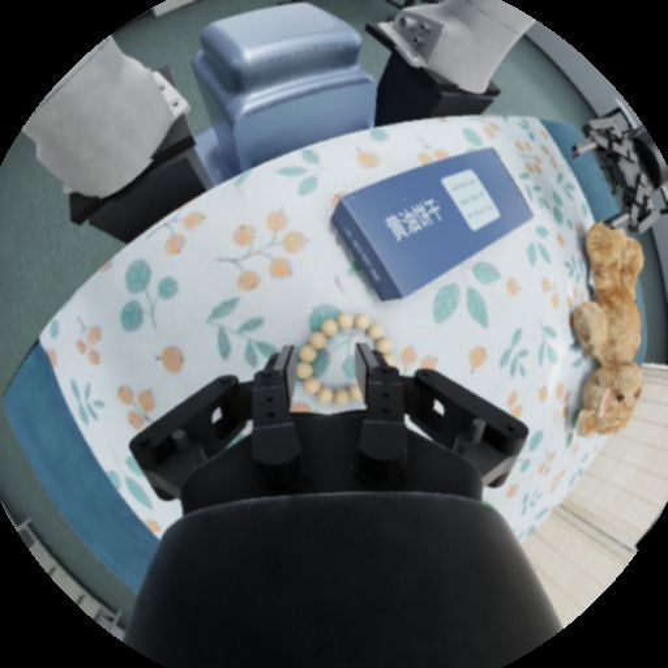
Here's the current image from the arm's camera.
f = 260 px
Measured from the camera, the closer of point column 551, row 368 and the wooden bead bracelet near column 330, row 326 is the wooden bead bracelet near column 330, row 326.
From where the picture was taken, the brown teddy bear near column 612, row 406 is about 0.211 m away.
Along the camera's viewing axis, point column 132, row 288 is 0.193 m out.
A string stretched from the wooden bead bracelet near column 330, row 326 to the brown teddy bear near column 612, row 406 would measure 0.437 m.
